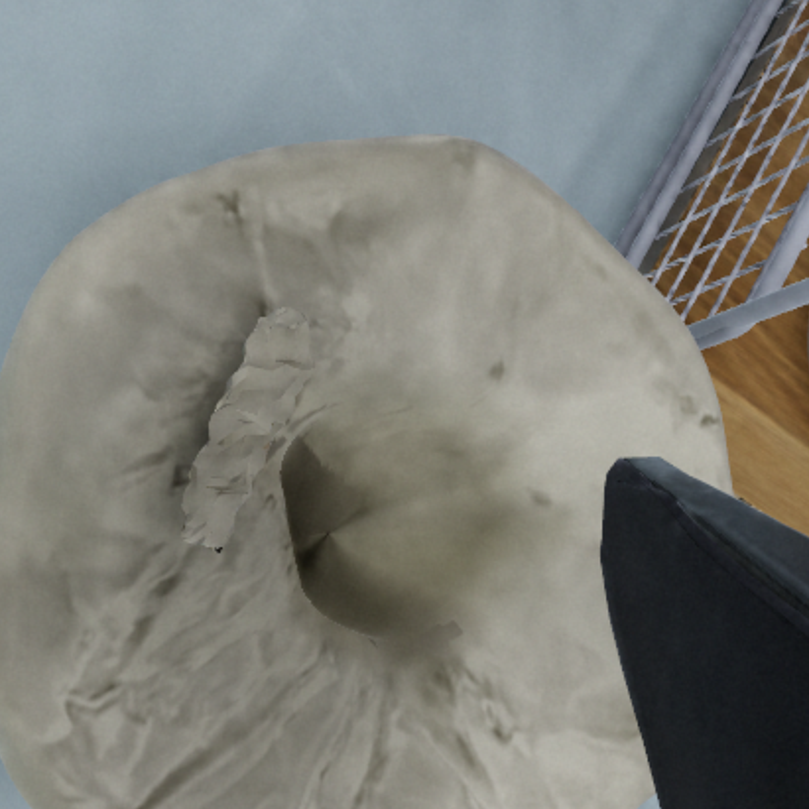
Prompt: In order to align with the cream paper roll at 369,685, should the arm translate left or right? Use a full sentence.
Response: To grasp the cream paper roll at 369,685, the jaws have to slide right.

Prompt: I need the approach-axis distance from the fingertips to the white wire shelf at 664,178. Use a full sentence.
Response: Ignoring sideways offset, the white wire shelf is ahead of the fingertips along the tool axis by 17 centimeters.

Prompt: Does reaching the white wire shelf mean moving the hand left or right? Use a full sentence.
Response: To reach the white wire shelf, the hand has to go right.

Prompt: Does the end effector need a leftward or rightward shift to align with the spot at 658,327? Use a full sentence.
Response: Horizontally, the spot at 658,327 is offset from the gripper to the right.

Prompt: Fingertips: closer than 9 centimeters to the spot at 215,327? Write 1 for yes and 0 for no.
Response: 1

